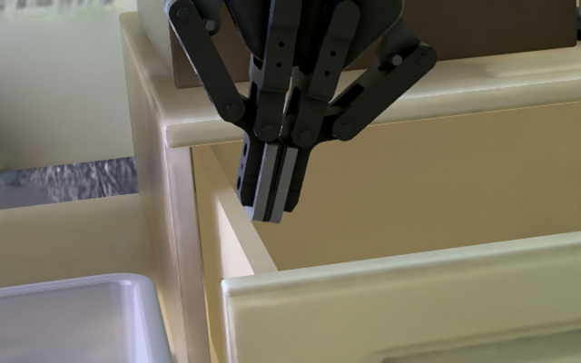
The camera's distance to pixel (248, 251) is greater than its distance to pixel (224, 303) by 144 millimeters.
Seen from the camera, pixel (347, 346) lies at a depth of 467 millimeters.
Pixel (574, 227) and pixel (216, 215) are 336 millimeters apart.
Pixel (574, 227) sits 928 millimeters from the camera.
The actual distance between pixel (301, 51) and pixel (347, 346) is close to 132 millimeters.
